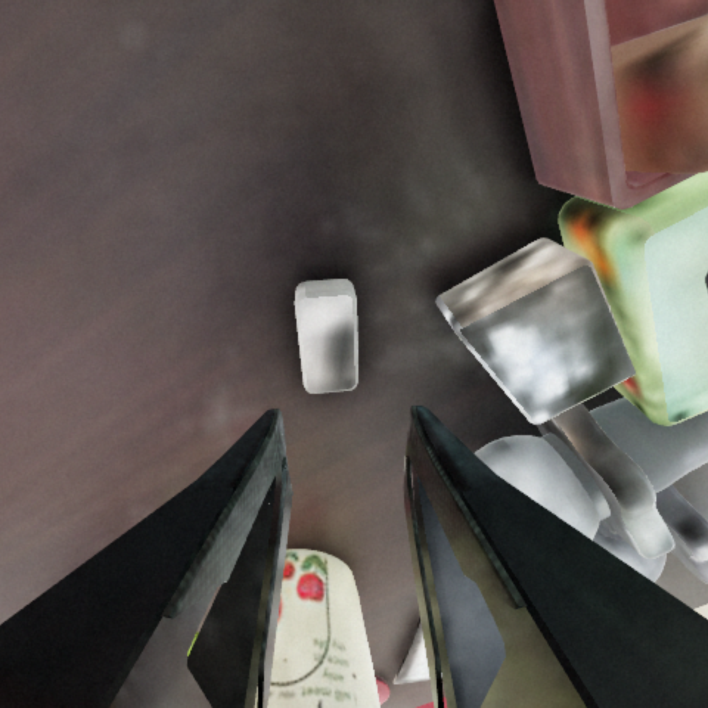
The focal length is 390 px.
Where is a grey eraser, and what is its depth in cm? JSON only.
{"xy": [325, 334], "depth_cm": 13.8}
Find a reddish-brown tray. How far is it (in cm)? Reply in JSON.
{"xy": [558, 87], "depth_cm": 9.5}
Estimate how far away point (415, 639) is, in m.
0.28
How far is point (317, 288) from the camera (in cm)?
13.3
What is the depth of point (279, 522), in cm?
8.7
